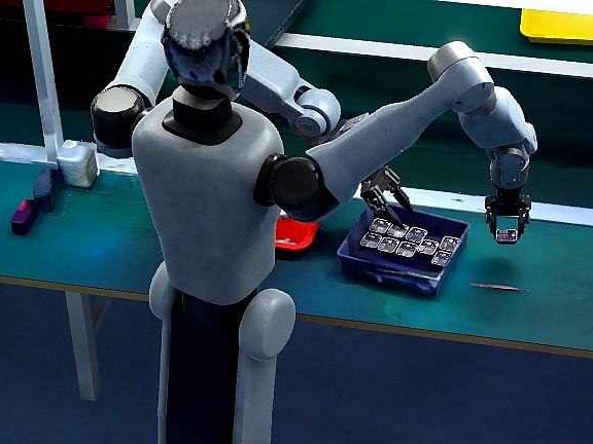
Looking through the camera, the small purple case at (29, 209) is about 14.5 feet away.
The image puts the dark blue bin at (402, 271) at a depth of 13.7 feet.
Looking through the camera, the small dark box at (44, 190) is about 14.5 feet away.
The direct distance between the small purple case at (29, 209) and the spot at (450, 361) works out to 4.1 feet.
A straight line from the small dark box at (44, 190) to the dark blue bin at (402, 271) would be 2.7 feet long.
